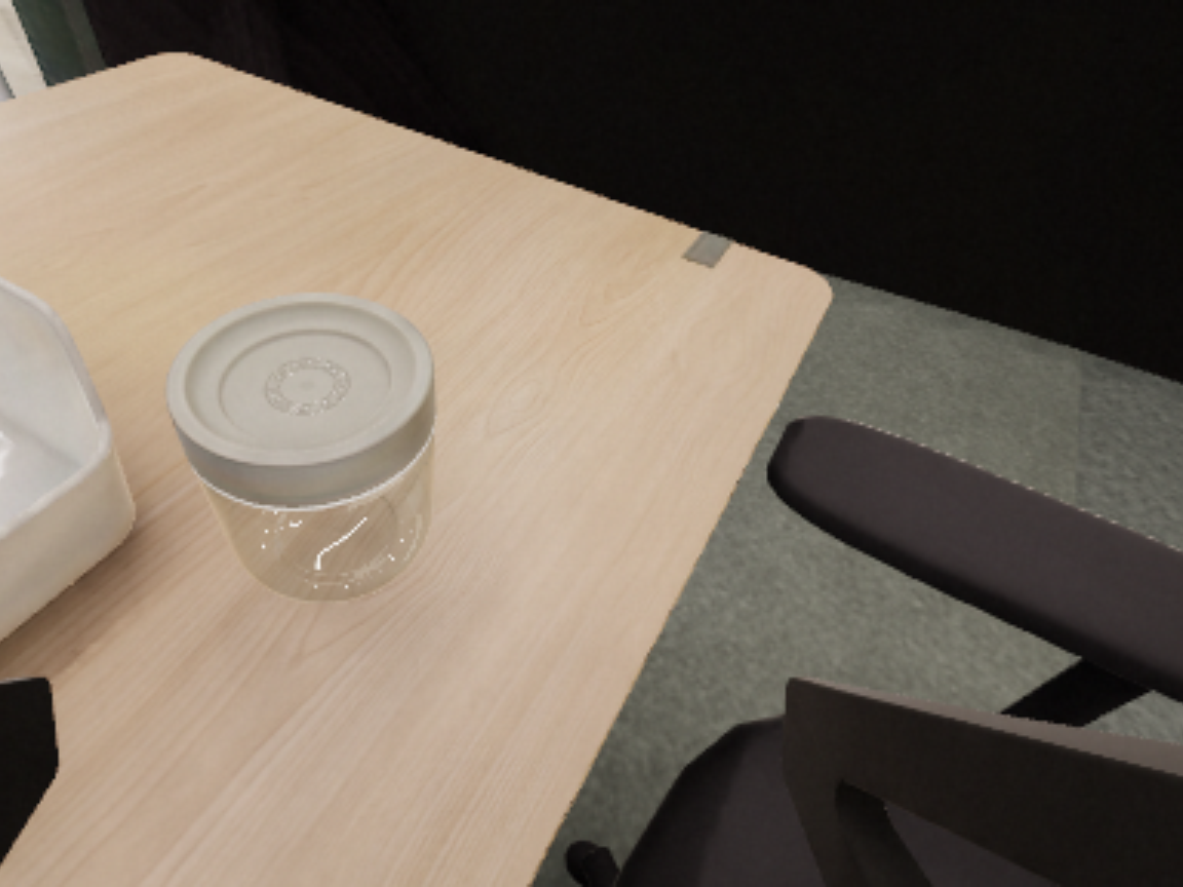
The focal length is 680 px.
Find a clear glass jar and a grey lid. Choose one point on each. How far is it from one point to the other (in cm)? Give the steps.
Clear glass jar: at (371, 522), depth ≈ 20.9 cm
Grey lid: at (294, 374), depth ≈ 21.4 cm
Gap across the image ≈ 5.3 cm
Depth gap = 21.4 − 20.9 = 0.5 cm
Distance = √(gap across the image² + depth gap²) = √(5.3² + 0.5²) = 5.3 cm
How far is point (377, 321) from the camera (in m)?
0.23
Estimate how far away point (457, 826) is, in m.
0.20
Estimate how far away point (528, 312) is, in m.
0.38
